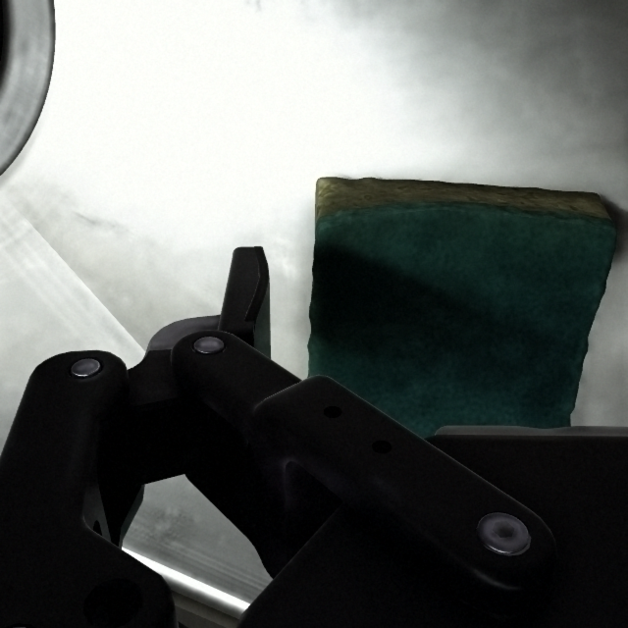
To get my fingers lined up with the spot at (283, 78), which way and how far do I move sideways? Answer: 0.040 m left.
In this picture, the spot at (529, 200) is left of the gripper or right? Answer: Right.
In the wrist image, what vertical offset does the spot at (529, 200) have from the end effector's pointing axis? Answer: 0.012 m up.
